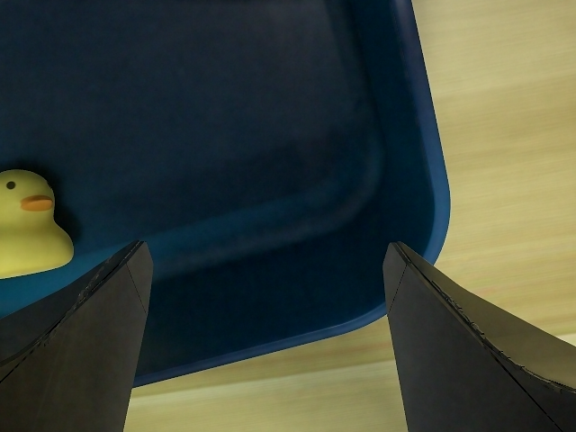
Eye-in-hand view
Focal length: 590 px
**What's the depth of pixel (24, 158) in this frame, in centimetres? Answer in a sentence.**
From the lens, pixel (24, 158) is about 24.5 cm away.

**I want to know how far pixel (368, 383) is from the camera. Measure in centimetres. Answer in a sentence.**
From the viewpoint of this photo, pixel (368, 383) is 31.5 cm away.

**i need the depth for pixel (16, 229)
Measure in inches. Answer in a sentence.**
The z-distance from the camera to pixel (16, 229) is 8.8 in.

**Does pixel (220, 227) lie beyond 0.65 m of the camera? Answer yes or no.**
No

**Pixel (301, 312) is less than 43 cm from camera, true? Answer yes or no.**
Yes

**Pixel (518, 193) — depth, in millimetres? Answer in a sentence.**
Pixel (518, 193) lies at roughly 259 mm from the camera.

